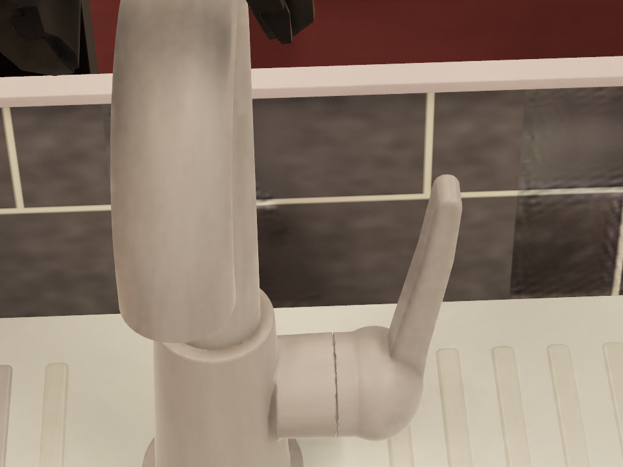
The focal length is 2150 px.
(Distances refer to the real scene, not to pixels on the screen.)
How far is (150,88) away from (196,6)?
2.3 centimetres

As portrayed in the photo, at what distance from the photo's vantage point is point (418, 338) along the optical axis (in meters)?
0.608

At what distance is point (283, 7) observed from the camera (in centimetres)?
43.2

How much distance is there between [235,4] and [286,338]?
16.3 centimetres

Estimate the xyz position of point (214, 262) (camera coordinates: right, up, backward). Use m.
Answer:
(-0.021, -0.006, -0.468)

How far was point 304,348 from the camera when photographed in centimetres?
61.8

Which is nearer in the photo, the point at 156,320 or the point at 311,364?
the point at 156,320

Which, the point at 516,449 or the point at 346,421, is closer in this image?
the point at 346,421

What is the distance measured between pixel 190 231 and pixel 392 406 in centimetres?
16.8

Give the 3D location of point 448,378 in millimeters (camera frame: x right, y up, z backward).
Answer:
(44, -46, -685)

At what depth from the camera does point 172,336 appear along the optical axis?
478mm

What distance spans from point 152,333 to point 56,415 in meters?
0.205

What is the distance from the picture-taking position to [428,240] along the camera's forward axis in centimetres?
58.2

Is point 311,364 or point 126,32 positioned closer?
point 126,32

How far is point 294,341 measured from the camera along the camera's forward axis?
621mm

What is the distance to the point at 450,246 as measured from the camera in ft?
1.912

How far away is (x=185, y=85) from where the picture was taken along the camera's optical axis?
1.504 ft
